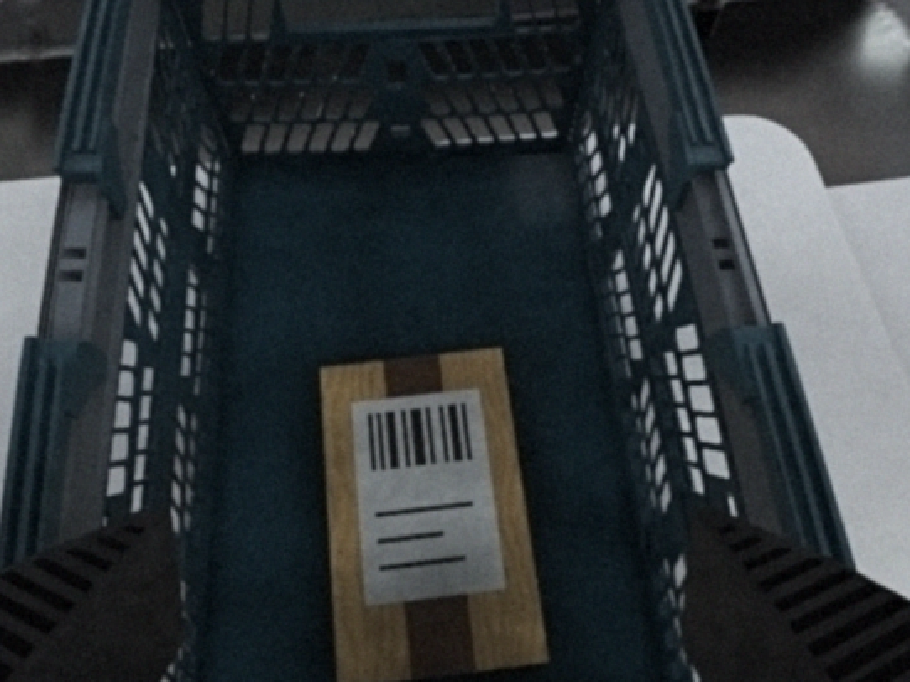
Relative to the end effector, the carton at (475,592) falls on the right.
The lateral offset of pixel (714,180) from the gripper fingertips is 83mm right.
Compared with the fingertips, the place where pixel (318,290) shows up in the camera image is higher.
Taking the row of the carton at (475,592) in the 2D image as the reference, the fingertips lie above it.
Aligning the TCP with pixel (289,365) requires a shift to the left.
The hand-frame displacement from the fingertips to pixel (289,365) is 79mm left, 31mm down and 221mm forward.
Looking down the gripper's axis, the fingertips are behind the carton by 135mm.
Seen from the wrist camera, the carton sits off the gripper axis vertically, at 102mm down.
